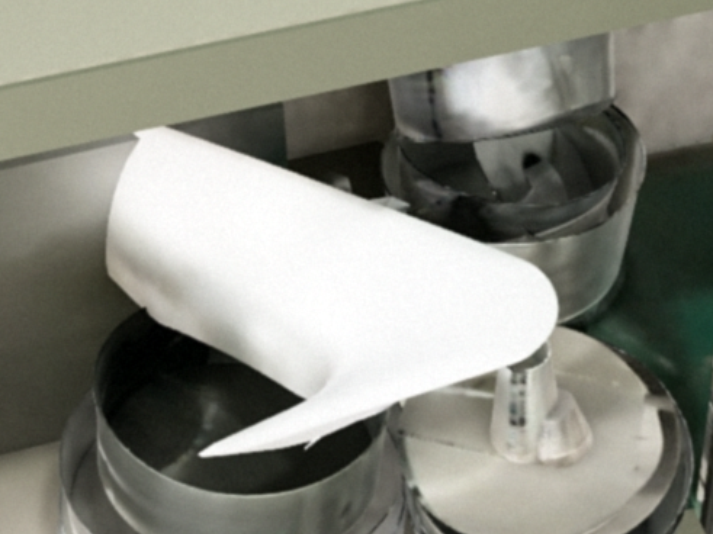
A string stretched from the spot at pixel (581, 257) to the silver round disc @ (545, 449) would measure 0.6 feet.
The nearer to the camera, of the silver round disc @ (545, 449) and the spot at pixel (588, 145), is the silver round disc @ (545, 449).
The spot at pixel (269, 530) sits 4.2 feet from the camera.
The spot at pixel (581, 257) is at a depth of 4.7 feet.
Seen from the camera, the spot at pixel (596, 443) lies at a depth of 4.4 feet.
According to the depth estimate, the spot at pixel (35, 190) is 4.4 feet from the camera.
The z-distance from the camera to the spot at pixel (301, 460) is 4.6 feet.
